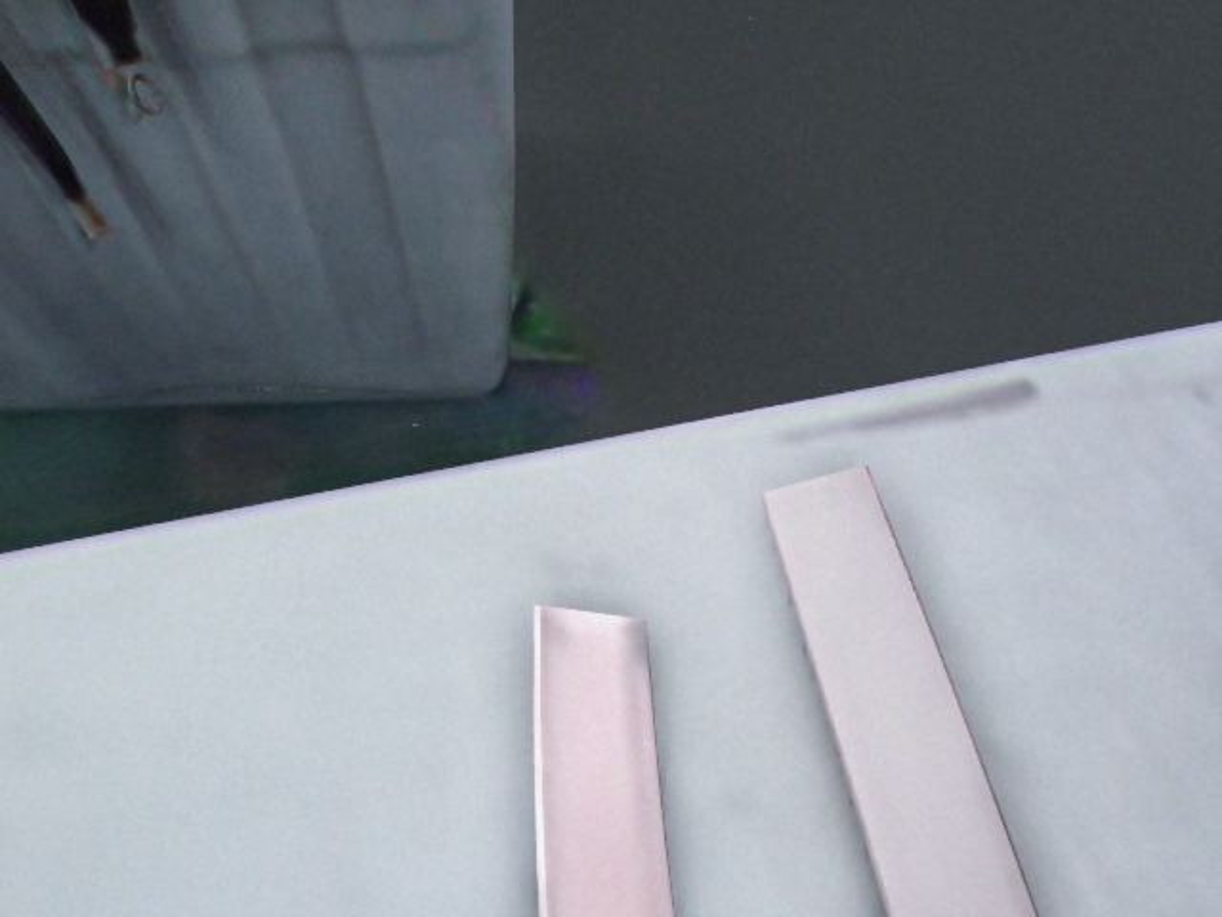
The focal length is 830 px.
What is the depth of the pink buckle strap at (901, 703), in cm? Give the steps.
Physical size ≈ 1.9 cm
Opposite edges: (830, 727), (954, 686)
Apparent size = √((954 - 830)² + (727 - 686)²) = 131 px
Depth = focal length × physical size / apparent size = 830 × 1.9 / 131 = 12.0 cm
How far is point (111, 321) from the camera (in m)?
0.881
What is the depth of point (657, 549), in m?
0.141
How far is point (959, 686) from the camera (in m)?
0.131
